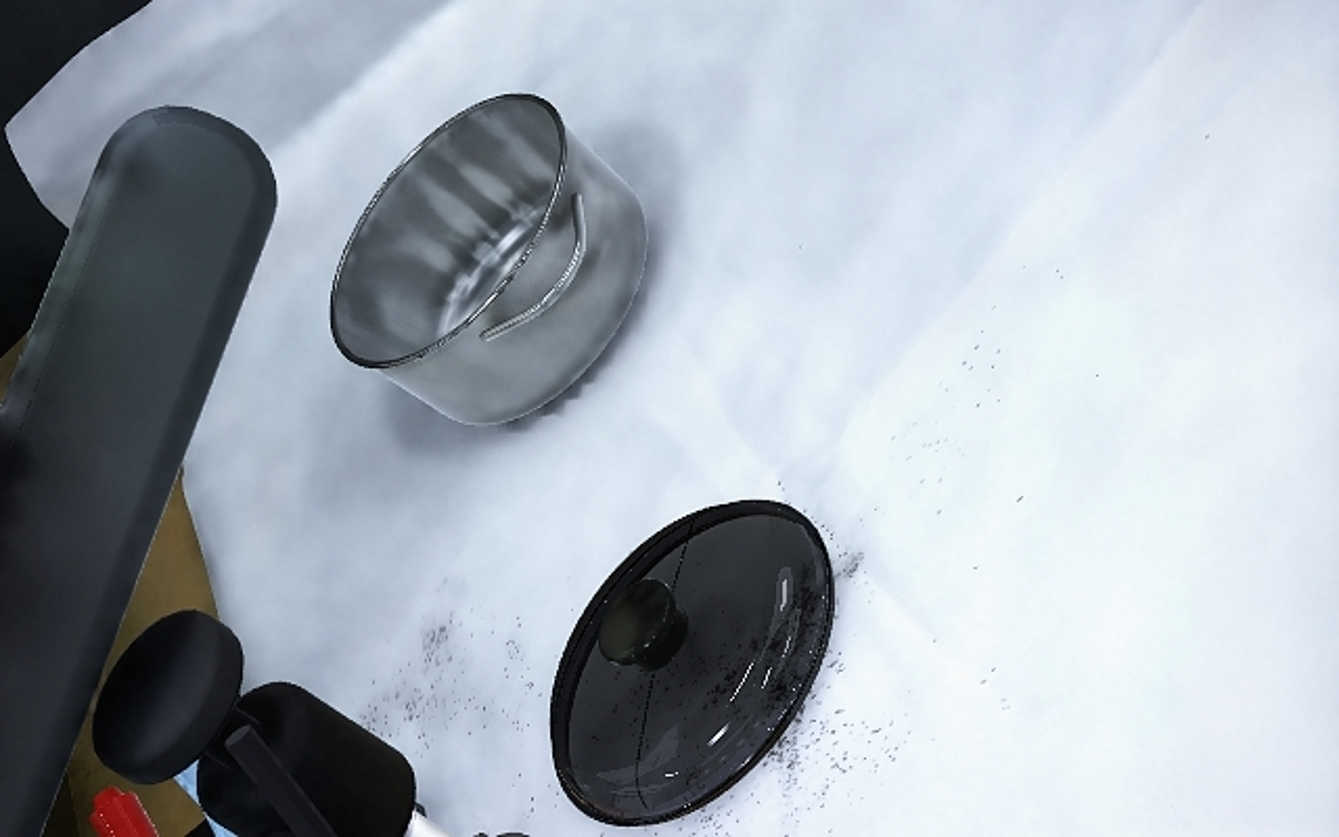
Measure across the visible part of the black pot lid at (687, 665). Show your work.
True size: about 12.3 cm
Edges: (588, 815), (792, 508)
Size in pixels = sqrt((792 - 588)^2 + (815 - 508)^2) = 369 px
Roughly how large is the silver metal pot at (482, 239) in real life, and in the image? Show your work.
True size: about 11.4 cm
Edges: (383, 375), (600, 158)
Size in pixels = sqrt((600 - 383)^2 + (375 - 158)^2) = 307 px
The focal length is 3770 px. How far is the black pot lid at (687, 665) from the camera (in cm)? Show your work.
Depth = focal length * true size / size in pixels = 3770 * 12.3 / 369 = 125.7 cm
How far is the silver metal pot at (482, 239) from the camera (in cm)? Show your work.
Depth = focal length * true size / size in pixels = 3770 * 11.4 / 307 = 140.0 cm
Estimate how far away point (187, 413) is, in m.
0.605
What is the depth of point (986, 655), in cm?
116.9
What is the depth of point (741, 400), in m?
1.330
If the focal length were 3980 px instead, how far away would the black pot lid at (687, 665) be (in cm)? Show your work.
Depth = focal length * true size / size in pixels = 3980 * 12.3 / 369 = 132.7 cm
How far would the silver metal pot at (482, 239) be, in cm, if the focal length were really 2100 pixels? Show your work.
Depth = focal length * true size / size in pixels = 2100 * 11.4 / 307 = 78.0 cm
